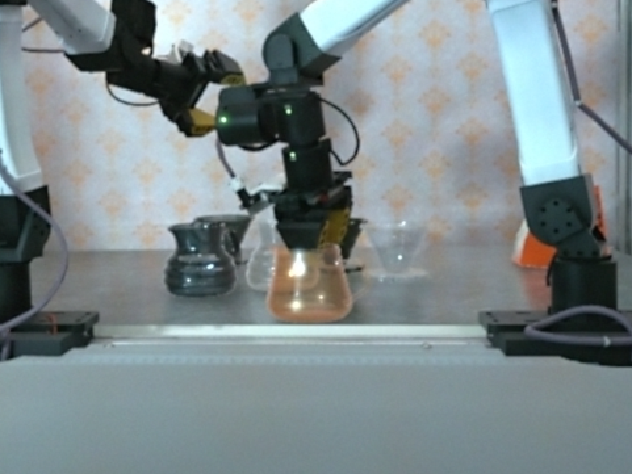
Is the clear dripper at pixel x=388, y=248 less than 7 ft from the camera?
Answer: yes
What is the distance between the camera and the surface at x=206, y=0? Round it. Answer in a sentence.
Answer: The depth of the surface at x=206, y=0 is 5 ft.
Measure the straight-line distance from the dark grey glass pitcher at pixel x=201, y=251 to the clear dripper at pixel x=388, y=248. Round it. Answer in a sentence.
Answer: The vector from the dark grey glass pitcher at pixel x=201, y=251 to the clear dripper at pixel x=388, y=248 has a length of 1 ft.
